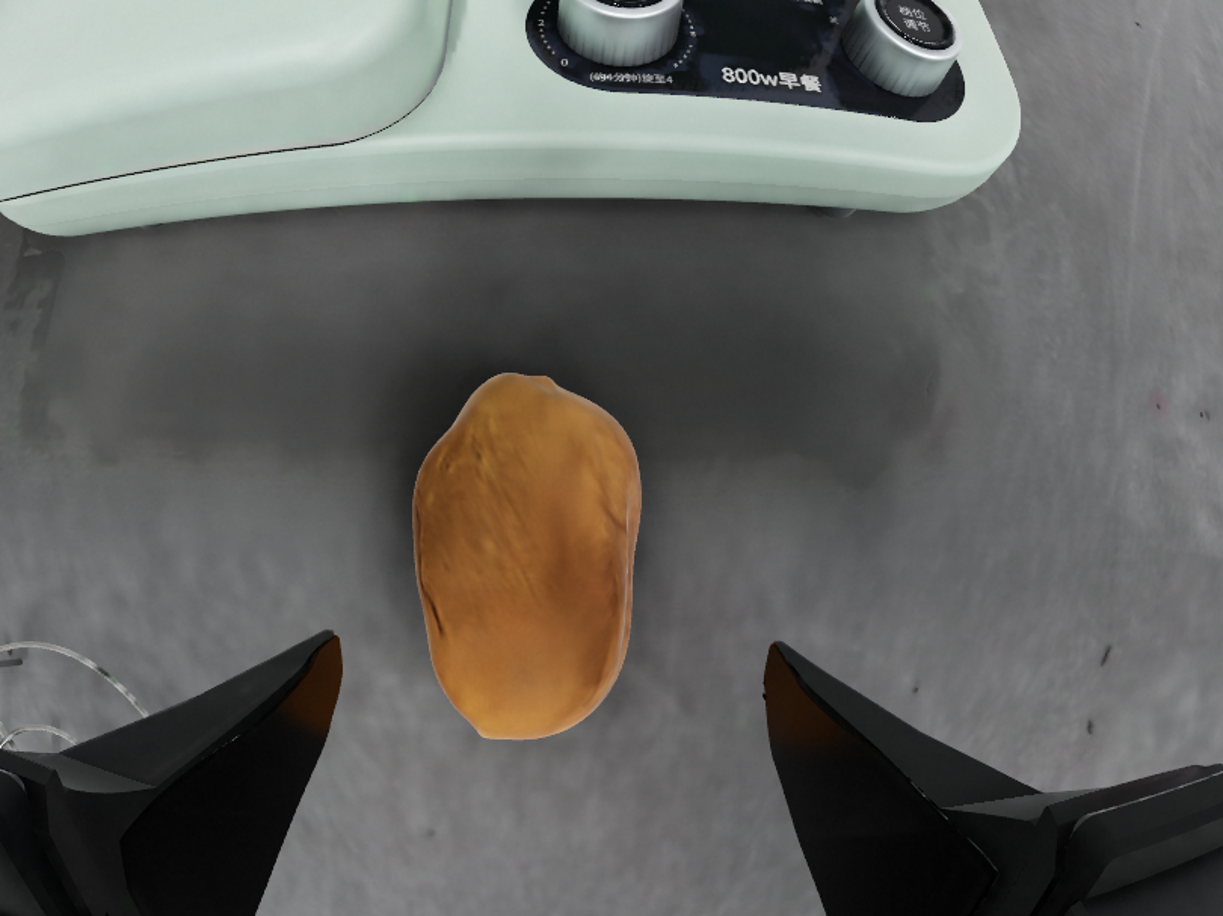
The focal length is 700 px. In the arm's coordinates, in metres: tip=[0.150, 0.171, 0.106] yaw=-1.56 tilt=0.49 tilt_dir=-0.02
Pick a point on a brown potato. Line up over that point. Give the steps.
Brown potato: pixel (505, 530)
Where the gripper would land: (554, 655)
Error right in the image ~ -0.012 m
Error up in the image ~ 0.028 m
Image right, in the arm's axes = (cos(yaw), sin(yaw)) = (cos(-1.56), sin(-1.56)) = (0.011, -1.000)
Image up, in the arm's axes = (-sin(yaw), cos(yaw)) = (1.000, 0.011)
Move = error right * image right + error up * image up = -0.012 * (0.011, -1.000) + 0.028 * (1.000, 0.011) = (0.028, 0.012) m
New position = tip + move = (0.150, 0.171) + (0.028, 0.012) = (0.178, 0.183) m
Length of the move = sqrt(0.028**2 + 0.012**2) = 0.030 m
Lined up before the move (within 0.02 m)? 0.030 >= 0.02, so no
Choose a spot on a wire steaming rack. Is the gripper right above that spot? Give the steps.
Wire steaming rack: pixel (67, 652)
Where the gripper would land: (554, 655)
Error right in the image ~ -0.138 m
Error up in the image ~ -0.016 m
Image right, in the arm's axes = (cos(yaw), sin(yaw)) = (cos(-1.56), sin(-1.56)) = (0.011, -1.000)
Image up, in the arm's axes = (-sin(yaw), cos(yaw)) = (1.000, 0.011)
Move = error right * image right + error up * image up = -0.138 * (0.011, -1.000) + (-0.016) * (1.000, 0.011) = (-0.018, 0.138) m
New position = tip + move = (0.150, 0.171) + (-0.018, 0.138) = (0.132, 0.309) m
Length of the move = sqrt((-0.018)**2 + 0.138**2) = 0.139 m
Lined up (within 0.02 m)? 0.139 >= 0.02, so no
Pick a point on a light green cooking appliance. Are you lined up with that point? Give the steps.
Light green cooking appliance: pixel (230, 32)
Where the gripper would land: (554, 655)
Error right in the image ~ -0.083 m
Error up in the image ~ 0.135 m
Image right, in the arm's axes = (cos(yaw), sin(yaw)) = (cos(-1.56), sin(-1.56)) = (0.011, -1.000)
Image up, in the arm's axes = (-sin(yaw), cos(yaw)) = (1.000, 0.011)
Move = error right * image right + error up * image up = -0.083 * (0.011, -1.000) + 0.135 * (1.000, 0.011) = (0.134, 0.084) m
New position = tip + move = (0.150, 0.171) + (0.134, 0.084) = (0.284, 0.255) m
Length of the move = sqrt(0.134**2 + 0.084**2) = 0.158 m
Lined up (within 0.02 m)? 0.158 >= 0.02, so no
